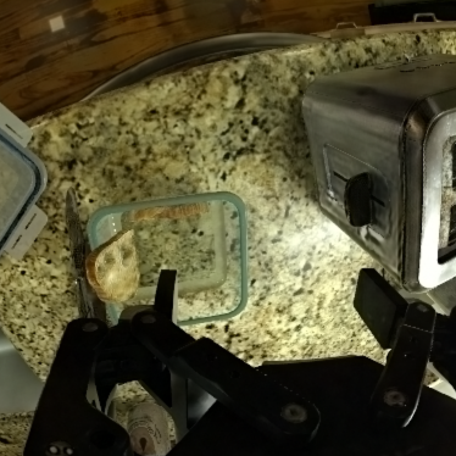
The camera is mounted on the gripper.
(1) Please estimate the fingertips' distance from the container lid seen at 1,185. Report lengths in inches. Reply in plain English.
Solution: About 13.1 inches from the container lid seen at 1,185.
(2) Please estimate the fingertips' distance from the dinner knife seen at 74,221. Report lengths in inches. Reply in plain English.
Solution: About 11.4 inches from the dinner knife seen at 74,221.
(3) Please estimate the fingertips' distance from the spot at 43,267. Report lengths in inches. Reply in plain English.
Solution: About 13.5 inches from the spot at 43,267.
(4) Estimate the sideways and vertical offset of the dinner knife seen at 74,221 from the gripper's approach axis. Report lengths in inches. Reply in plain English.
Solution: In the gripper frame, pointing the fingers straight at the dinner knife seen at 74,221 calls for a shift of 7.1 inches to the left and 1.8 inches down.
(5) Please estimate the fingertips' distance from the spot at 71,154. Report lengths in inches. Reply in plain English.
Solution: About 11.0 inches from the spot at 71,154.
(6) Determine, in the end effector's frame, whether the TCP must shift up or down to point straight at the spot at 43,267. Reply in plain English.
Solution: In the tool frame, the vertical direction toward the spot at 43,267 is down.
